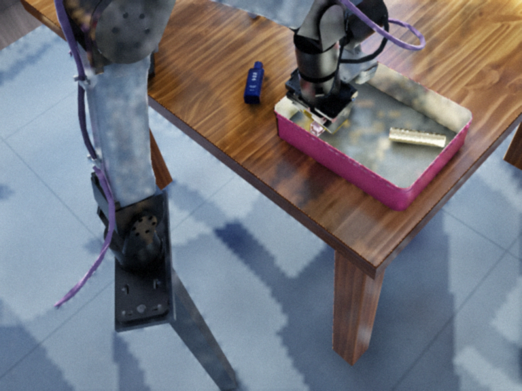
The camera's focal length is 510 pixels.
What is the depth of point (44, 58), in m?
2.19
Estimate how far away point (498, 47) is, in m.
0.89
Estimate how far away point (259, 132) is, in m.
0.84
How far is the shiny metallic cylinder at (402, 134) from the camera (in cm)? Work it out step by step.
Physical span ≈ 4.1 cm
Edge pixels: (389, 133), (417, 137)
Span in pixels = √((417 − 389)² + (137 − 133)²) = 28 px
Depth = focal length × physical span ÷ span in pixels = 510 × 4.1 ÷ 28 = 74.7 cm
